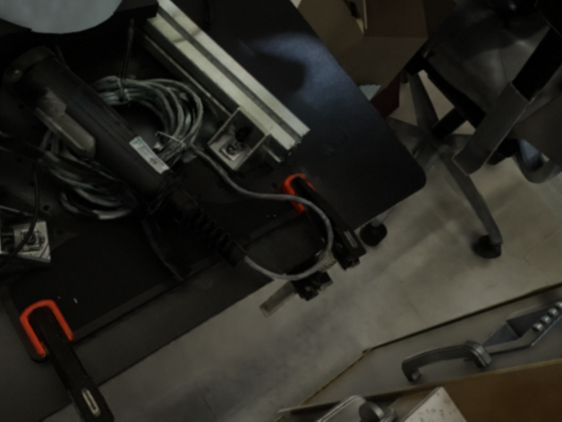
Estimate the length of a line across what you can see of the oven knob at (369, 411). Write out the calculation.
Real size ≈ 4.1 cm
Edges: (358, 411), (390, 411)
Size in pixels = 390 - 358 = 32 px
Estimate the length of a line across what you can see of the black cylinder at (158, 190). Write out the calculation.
Real size ≈ 24.7 cm
Edges: (15, 60), (237, 263)
Size in pixels = sqrt((237 - 15)^2 + (263 - 60)^2) = 301 px
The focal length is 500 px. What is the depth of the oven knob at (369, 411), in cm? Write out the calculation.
Distance from the camera = focal length * real size / size in pixels = 500 * 4.1 / 32 = 64.1 cm
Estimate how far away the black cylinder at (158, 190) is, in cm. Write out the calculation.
Distance from the camera = focal length * real size / size in pixels = 500 * 24.7 / 301 = 41.0 cm
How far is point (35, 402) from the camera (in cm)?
37.5
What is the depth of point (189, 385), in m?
1.094
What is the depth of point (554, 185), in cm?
172.7
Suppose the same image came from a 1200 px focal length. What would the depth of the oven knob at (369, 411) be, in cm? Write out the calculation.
Distance from the camera = focal length * real size / size in pixels = 1200 * 4.1 / 32 = 153.8 cm
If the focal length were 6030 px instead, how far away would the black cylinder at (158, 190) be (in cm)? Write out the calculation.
Distance from the camera = focal length * real size / size in pixels = 6030 * 24.7 / 301 = 494.8 cm
